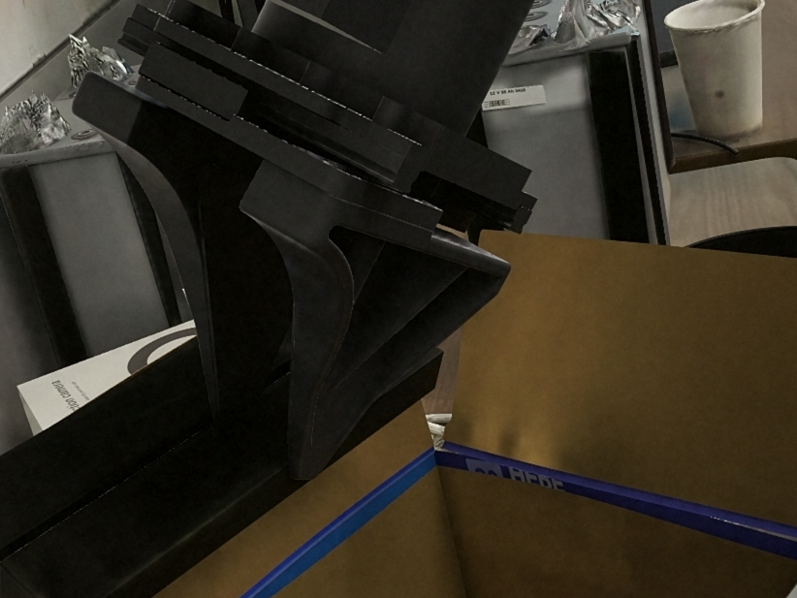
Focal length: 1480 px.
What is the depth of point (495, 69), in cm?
34.3
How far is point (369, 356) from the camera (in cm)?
38.1
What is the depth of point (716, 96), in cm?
132.6
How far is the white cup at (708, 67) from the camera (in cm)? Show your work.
Physical size ≈ 7.1 cm
Opposite edges: (679, 67), (762, 67)
Size in the image = 762 - 679 = 83 px
Depth = focal length * physical size / size in the image = 1480 * 7.1 / 83 = 126.6 cm
